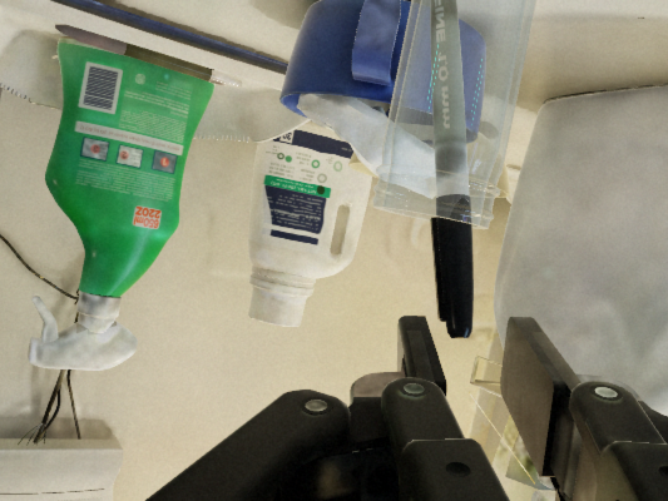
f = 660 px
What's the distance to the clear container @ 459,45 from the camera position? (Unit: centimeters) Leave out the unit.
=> 21.9
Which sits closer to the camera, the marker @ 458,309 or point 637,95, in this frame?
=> marker @ 458,309
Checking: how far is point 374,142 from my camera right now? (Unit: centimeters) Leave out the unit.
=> 31.0
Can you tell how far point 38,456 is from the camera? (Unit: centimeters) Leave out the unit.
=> 84.1
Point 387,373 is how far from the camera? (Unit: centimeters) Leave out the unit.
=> 13.8
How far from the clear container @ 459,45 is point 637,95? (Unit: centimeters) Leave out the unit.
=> 19.2
